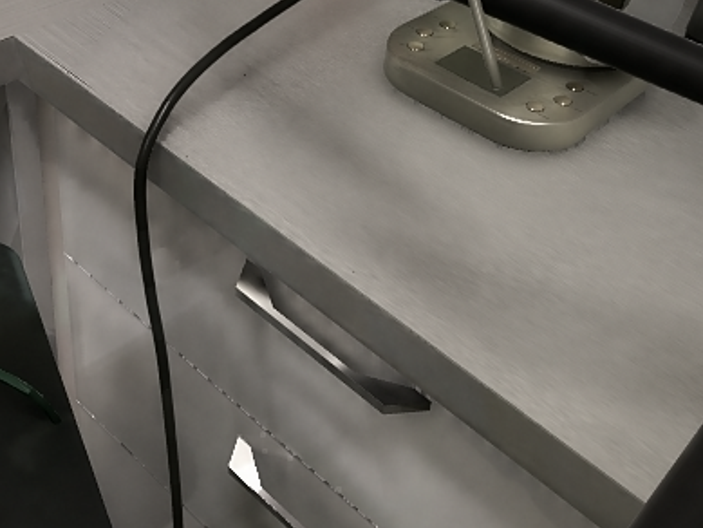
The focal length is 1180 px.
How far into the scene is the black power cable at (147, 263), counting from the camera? About 826 millimetres.
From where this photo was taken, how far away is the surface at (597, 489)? I'd say 624 millimetres.
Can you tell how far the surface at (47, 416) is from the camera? It's roughly 576 millimetres from the lens.
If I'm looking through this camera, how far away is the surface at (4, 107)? Looks like 945 millimetres.
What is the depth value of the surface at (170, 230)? Maybe 889 millimetres.
